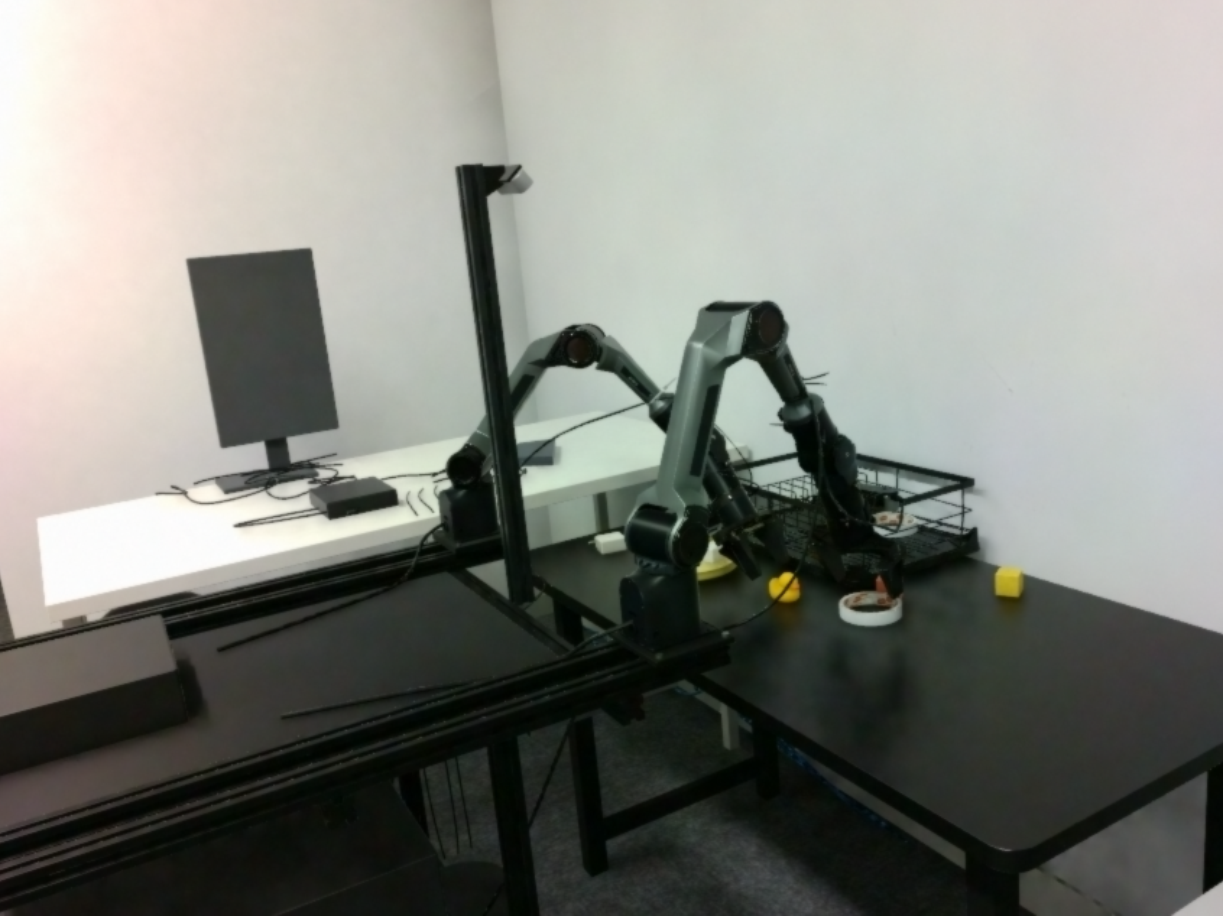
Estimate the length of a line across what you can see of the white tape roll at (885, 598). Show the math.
Real size ≈ 8.9 cm
Edge pixels: (840, 608), (901, 608)
Size in the image = 901 − 840 = 61 px
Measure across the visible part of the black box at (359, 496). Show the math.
Real size ≈ 17.3 cm
Edge pixels: (314, 505), (395, 489)
Size in the image = √((395 − 314)² + (505 − 489)²) = 83 px
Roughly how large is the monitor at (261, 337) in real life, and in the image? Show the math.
Real size ≈ 50.1 cm
Edge pixels: (248, 253), (282, 466)
Size in the image = √((282 − 248)² + (466 − 253)²) = 216 px
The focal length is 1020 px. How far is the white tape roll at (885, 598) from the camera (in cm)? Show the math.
Depth = focal length × real size ÷ size in the image = 1020 × 8.9 ÷ 61 = 148.8 cm
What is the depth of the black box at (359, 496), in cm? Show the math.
Depth = focal length × real size ÷ size in the image = 1020 × 17.3 ÷ 83 = 212.6 cm
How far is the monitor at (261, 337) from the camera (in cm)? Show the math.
Depth = focal length × real size ÷ size in the image = 1020 × 50.1 ÷ 216 = 236.6 cm
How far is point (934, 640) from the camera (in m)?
1.418
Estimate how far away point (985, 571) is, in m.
1.659
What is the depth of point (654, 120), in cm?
241.7
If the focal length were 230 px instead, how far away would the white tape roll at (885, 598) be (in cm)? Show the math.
Depth = focal length × real size ÷ size in the image = 230 × 8.9 ÷ 61 = 33.6 cm
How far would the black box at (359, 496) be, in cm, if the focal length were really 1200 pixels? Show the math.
Depth = focal length × real size ÷ size in the image = 1200 × 17.3 ÷ 83 = 250.1 cm
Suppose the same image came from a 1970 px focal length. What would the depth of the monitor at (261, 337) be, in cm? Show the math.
Depth = focal length × real size ÷ size in the image = 1970 × 50.1 ÷ 216 = 456.9 cm
